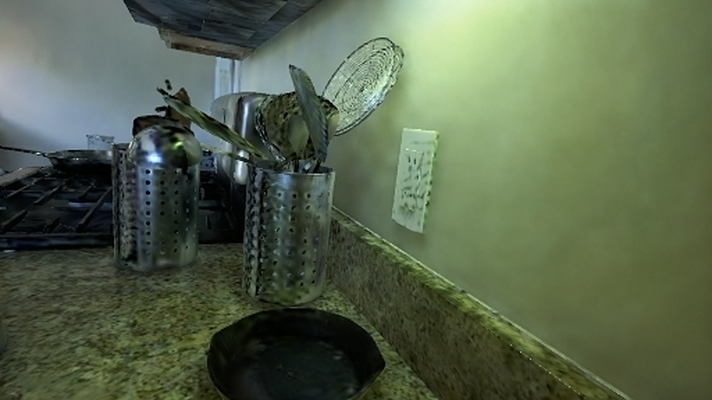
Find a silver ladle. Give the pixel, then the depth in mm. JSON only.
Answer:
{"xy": [143, 145], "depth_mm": 395}

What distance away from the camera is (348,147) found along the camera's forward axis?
0.60 meters

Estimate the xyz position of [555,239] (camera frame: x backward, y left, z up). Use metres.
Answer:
(-0.267, -0.146, -0.029)

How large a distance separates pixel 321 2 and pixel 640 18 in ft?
2.05

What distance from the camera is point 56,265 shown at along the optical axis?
53.0cm

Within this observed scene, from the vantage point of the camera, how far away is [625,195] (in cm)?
22.5

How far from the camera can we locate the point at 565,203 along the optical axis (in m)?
0.26

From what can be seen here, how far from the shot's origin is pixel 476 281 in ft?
1.11

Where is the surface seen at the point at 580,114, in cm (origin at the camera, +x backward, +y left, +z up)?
(-25.1, -15.5, 5.9)

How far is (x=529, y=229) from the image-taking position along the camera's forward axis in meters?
0.29

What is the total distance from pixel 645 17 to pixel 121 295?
58.4 centimetres

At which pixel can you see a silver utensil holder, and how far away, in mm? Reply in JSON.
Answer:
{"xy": [259, 285], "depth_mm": 480}

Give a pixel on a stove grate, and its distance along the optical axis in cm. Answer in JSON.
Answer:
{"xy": [67, 238], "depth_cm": 59.3}

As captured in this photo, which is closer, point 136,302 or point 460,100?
point 460,100

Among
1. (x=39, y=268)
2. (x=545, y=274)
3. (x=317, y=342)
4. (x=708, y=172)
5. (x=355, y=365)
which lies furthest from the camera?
(x=39, y=268)

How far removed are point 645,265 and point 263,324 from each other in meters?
0.34

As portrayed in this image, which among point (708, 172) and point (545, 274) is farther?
point (545, 274)

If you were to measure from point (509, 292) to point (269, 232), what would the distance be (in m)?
0.29

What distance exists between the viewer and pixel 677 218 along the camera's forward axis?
0.20 meters

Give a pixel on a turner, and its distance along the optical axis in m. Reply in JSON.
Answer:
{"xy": [299, 78], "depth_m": 0.351}

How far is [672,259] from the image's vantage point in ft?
0.67
